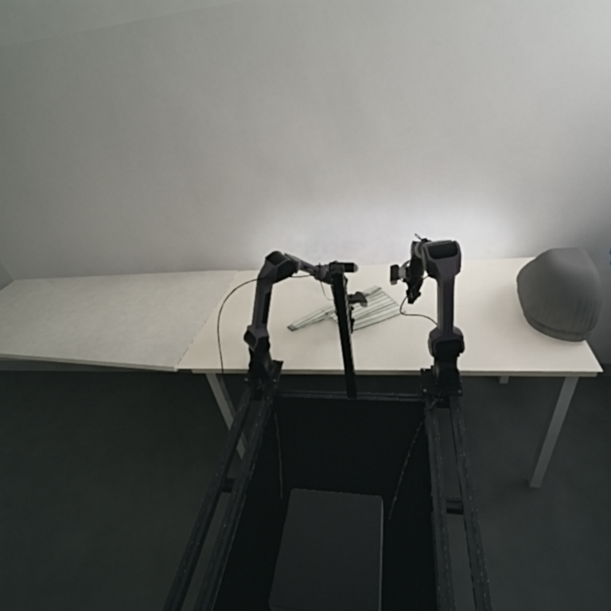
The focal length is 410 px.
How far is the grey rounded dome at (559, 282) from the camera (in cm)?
139.7
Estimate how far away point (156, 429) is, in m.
2.342
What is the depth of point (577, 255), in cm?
134.0
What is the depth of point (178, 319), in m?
1.854
